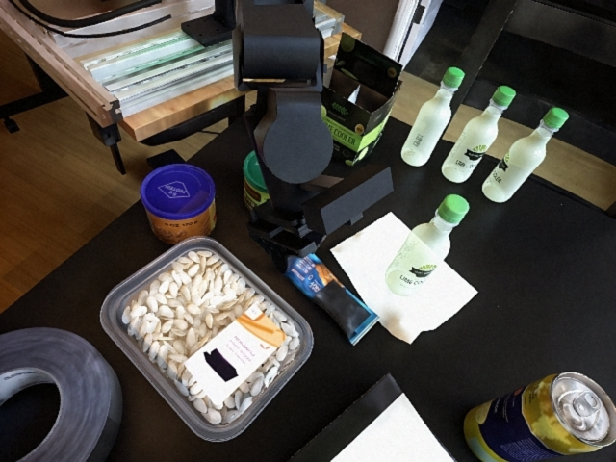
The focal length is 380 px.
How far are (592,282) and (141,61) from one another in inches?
32.63

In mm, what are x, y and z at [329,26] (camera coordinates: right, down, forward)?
(51, -486, 898)

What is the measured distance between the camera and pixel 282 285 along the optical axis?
0.48 metres

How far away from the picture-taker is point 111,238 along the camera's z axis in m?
0.48

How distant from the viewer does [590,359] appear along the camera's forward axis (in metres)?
0.48

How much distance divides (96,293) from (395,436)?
35.3 cm

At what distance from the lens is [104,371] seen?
1.137ft

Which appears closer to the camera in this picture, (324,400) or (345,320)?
(324,400)

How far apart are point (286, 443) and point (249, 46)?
371 mm

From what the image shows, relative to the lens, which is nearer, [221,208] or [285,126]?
[285,126]

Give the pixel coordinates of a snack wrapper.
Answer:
[308, 273]

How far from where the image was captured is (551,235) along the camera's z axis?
603 mm

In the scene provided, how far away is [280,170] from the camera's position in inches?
11.81

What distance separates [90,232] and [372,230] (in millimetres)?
1136

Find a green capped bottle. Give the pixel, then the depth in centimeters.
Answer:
[528, 150], 54.6 centimeters

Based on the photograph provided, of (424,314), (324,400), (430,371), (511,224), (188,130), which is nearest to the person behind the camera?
(324,400)

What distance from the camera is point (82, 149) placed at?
1.52m

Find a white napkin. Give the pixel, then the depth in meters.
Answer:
(414, 311), 0.479 meters

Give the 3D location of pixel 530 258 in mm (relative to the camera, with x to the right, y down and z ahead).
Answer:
(335, 41, 568)

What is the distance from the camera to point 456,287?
51.3cm
